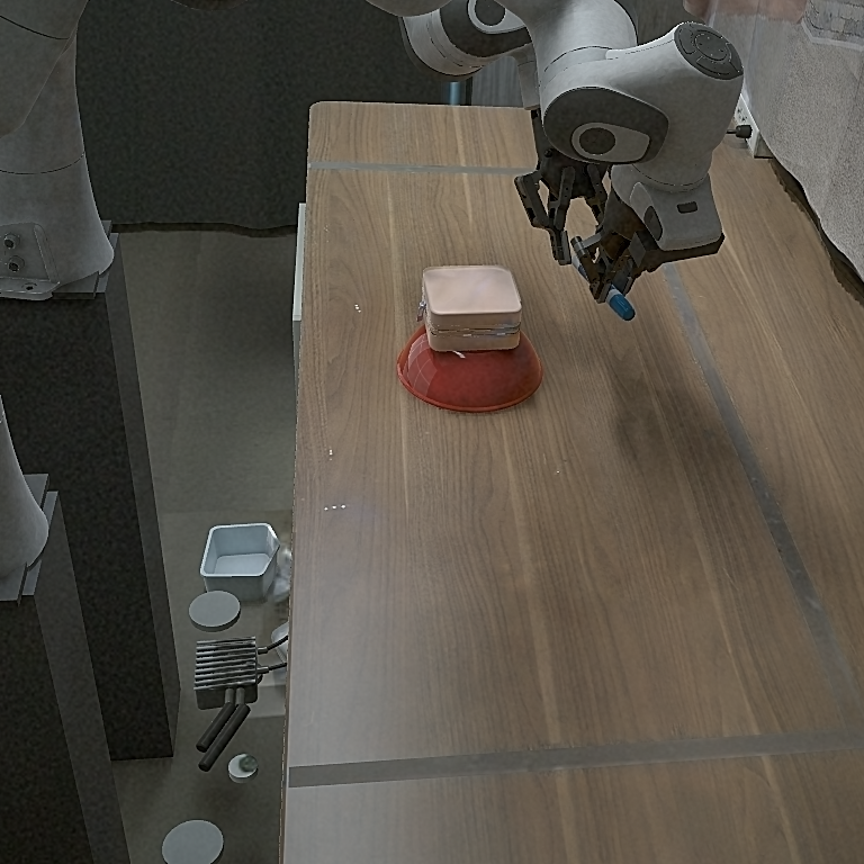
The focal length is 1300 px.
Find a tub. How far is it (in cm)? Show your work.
Location: (232, 566)
Edges: (203, 555), (276, 565)
Apparent span = sqrt((276 - 203)^2 + (565 - 555)^2) = 74 px
Real span ≈ 13.0 cm
Distance = focal length * real span / apparent span = 1300 * 13.0 / 74 = 228.4 cm
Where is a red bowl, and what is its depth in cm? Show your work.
Location: (515, 376)
Edges: (397, 365), (543, 373)
Apparent span = sqrt((543 - 397)^2 + (373 - 365)^2) = 146 px
Real span ≈ 16.3 cm
Distance = focal length * real span / apparent span = 1300 * 16.3 / 146 = 145.1 cm
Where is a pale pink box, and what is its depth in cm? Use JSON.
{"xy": [488, 311], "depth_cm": 138.6}
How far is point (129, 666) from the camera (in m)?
1.922
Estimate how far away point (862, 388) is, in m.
1.521
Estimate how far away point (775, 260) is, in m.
1.742
